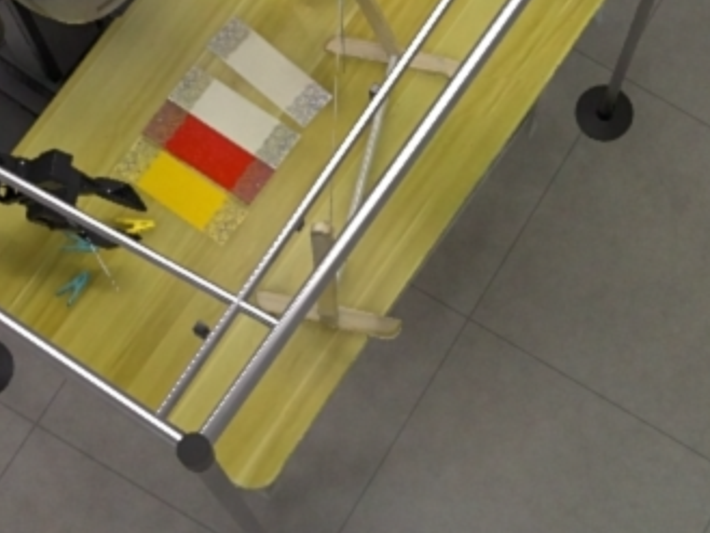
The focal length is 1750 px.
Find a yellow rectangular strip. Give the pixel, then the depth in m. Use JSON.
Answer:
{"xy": [169, 180], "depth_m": 2.732}

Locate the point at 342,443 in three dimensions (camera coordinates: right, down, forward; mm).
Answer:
(-24, 338, 3377)

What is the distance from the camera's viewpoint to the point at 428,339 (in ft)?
11.228

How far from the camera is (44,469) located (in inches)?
132.86

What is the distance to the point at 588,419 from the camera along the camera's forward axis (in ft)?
11.089

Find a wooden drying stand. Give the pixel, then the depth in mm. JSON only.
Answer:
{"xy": [391, 55], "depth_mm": 2754}

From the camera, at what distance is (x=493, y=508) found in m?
3.343

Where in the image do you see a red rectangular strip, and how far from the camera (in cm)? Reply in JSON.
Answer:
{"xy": [219, 162], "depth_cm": 273.8}

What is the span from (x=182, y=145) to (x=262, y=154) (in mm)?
124

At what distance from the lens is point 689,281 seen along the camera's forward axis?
3442mm

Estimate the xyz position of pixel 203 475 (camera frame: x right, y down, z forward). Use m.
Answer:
(-0.145, 0.202, 1.718)

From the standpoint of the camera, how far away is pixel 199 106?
9.055 ft

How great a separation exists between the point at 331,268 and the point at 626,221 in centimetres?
188.8

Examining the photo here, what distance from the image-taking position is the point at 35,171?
2414mm

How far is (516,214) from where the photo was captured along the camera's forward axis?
11.416 feet
